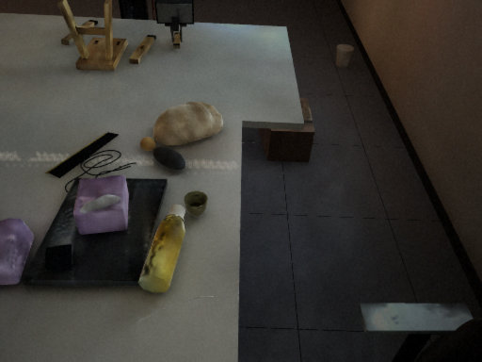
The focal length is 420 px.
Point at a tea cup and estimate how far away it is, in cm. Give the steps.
Location: (193, 203)
Opposite edges: (196, 191), (196, 216)
Size in pixels = 216 − 191 = 25 px
Physical size ≈ 6.1 cm
Distance from the camera = focal length × physical size / size in pixels = 420 × 6.1 / 25 = 102.5 cm
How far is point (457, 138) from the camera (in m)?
1.925
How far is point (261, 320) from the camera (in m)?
1.594
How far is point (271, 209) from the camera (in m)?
2.046
